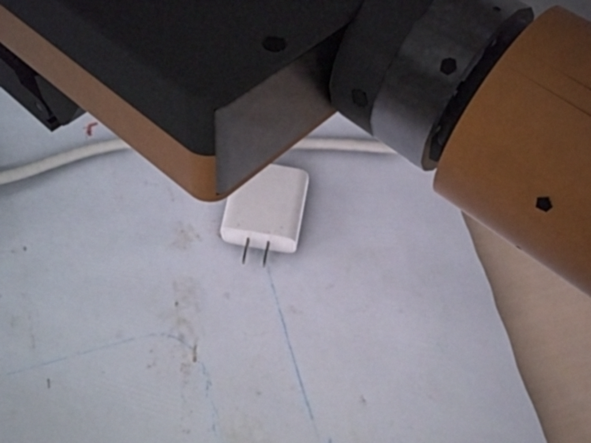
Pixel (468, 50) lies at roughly 14 centimeters from the camera.
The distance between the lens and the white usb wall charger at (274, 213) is 40 centimeters.
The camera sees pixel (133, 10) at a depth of 14 centimeters.
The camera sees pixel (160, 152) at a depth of 15 centimeters.
